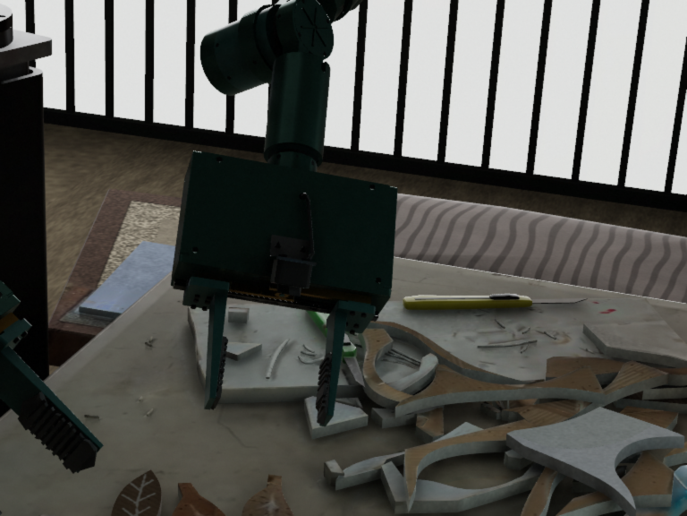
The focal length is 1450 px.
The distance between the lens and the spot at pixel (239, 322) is 4.2 ft.
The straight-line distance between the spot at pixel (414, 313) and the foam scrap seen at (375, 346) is 0.3 ft.
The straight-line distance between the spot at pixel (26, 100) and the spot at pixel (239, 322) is 0.9 ft.
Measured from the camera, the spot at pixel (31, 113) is 4.3 ft away.
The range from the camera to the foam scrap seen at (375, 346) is 4.1 ft.
